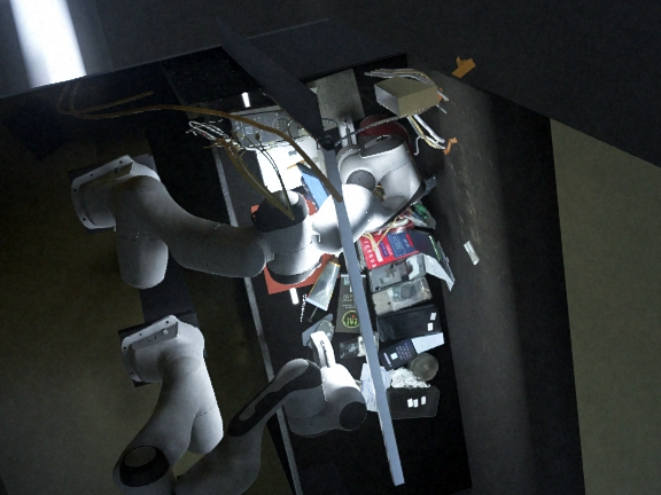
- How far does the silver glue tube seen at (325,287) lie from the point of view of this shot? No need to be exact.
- 2.6 m
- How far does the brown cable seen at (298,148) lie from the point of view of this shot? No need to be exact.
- 1.8 m
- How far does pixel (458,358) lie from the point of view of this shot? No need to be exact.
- 2.7 m
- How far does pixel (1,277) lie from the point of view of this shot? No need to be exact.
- 3.1 m
